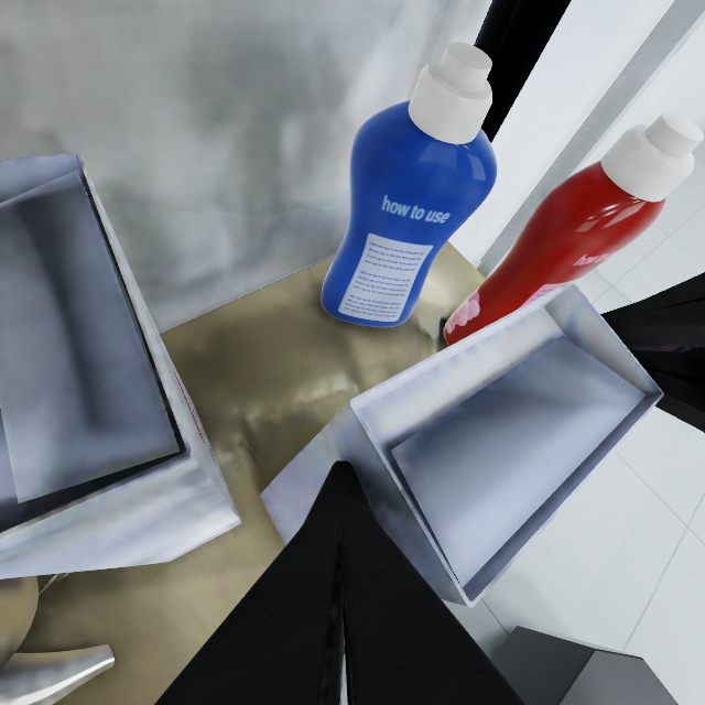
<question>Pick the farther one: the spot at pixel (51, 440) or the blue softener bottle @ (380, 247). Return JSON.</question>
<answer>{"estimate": "blue softener bottle @ (380, 247)"}</answer>
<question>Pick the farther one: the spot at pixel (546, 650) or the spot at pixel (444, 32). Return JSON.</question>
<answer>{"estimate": "spot at pixel (546, 650)"}</answer>
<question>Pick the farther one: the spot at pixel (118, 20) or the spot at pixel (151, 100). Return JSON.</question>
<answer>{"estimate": "spot at pixel (151, 100)"}</answer>
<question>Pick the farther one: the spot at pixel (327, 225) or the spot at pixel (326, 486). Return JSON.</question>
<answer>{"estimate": "spot at pixel (327, 225)"}</answer>
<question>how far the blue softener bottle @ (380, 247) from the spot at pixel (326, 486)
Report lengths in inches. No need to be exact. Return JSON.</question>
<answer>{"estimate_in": 9}</answer>
